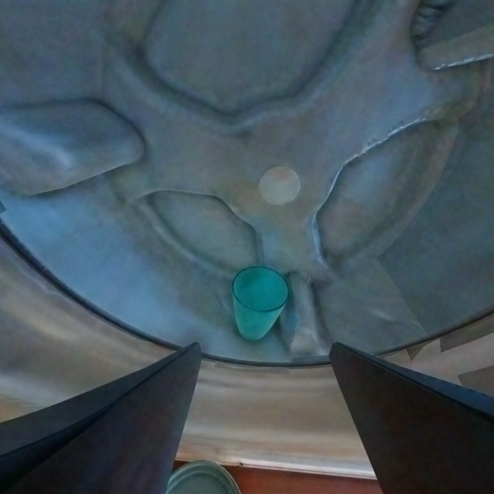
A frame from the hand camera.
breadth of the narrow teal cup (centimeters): 4
